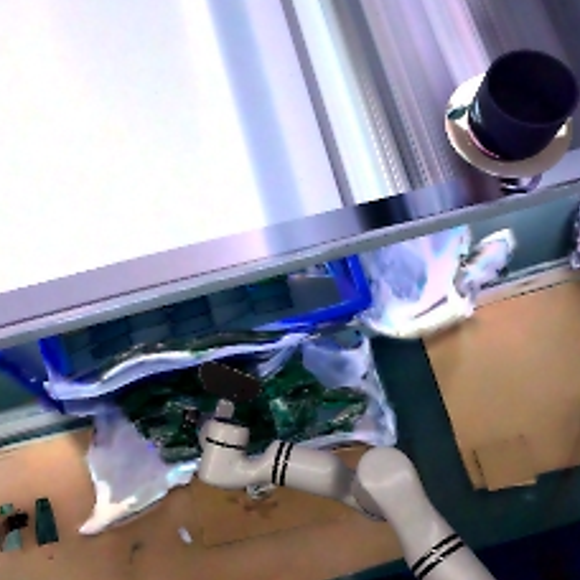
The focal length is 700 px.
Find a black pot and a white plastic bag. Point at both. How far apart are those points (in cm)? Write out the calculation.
Black pot: at (499, 123), depth ≈ 84.5 cm
White plastic bag: at (105, 385), depth ≈ 119.1 cm
Gap across the image ≈ 63.4 cm
Depth gap = 119.1 - 84.5 = 34.6 cm
Distance = sqrt(gap across the image^2 + depth gap^2) = sqrt(63.4^2 + 34.6^2) = 72.2 cm
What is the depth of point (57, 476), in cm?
127.2
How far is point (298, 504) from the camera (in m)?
1.256
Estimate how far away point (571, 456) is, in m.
1.283
